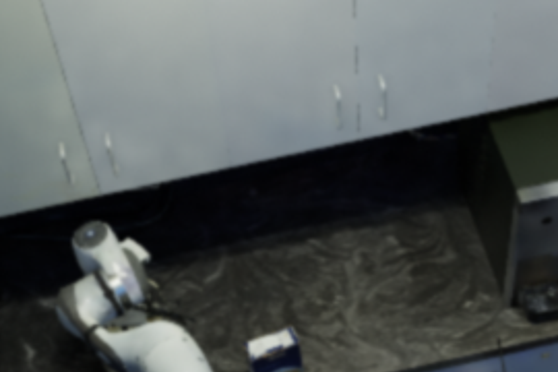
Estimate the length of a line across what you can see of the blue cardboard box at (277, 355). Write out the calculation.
Real size: about 11.8 cm
Edge pixels: (248, 367), (299, 348)
Size in the image = sqrt((299 - 248)^2 + (367 - 348)^2) = 54 px
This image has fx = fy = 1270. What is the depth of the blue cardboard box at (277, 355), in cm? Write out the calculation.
Depth = focal length * real size / size in the image = 1270 * 11.8 / 54 = 277.5 cm
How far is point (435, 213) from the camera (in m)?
2.990
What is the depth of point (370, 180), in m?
3.067
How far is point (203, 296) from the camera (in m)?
2.906
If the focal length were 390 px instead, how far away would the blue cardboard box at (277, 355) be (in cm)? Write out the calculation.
Depth = focal length * real size / size in the image = 390 * 11.8 / 54 = 85.2 cm
